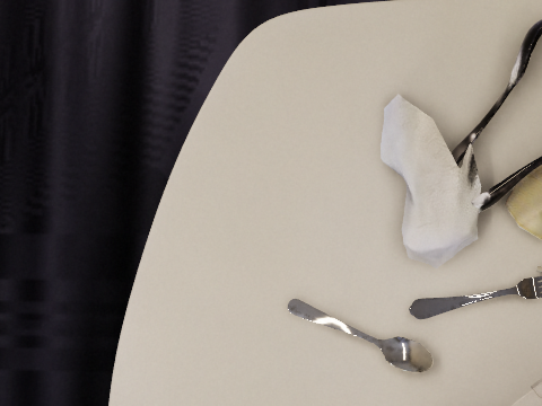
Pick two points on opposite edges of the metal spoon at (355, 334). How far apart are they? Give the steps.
Physical size ≈ 16.8 cm
Edge pixels: (288, 307), (432, 365)
Size in the image = √((432 - 288)² + (365 - 307)²) = 155 px
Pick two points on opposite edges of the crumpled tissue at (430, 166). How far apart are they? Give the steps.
Physical size ≈ 16.7 cm
Edge pixels: (414, 106), (454, 255)
Size in the image = √((454 - 414)² + (255 - 106)²) = 154 px
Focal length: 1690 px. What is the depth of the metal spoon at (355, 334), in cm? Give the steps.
Depth = focal length · physical size / size in the image = 1690 · 16.8 / 155 = 183.2 cm
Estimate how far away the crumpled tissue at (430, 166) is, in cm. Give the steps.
Depth = focal length · physical size / size in the image = 1690 · 16.7 / 154 = 183.3 cm
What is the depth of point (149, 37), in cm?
270.1
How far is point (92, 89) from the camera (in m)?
2.70
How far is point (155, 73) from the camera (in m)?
2.69
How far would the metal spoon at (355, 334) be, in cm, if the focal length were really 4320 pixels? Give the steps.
Depth = focal length · physical size / size in the image = 4320 · 16.8 / 155 = 468.2 cm
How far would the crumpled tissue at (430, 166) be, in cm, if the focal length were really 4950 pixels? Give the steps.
Depth = focal length · physical size / size in the image = 4950 · 16.7 / 154 = 536.8 cm
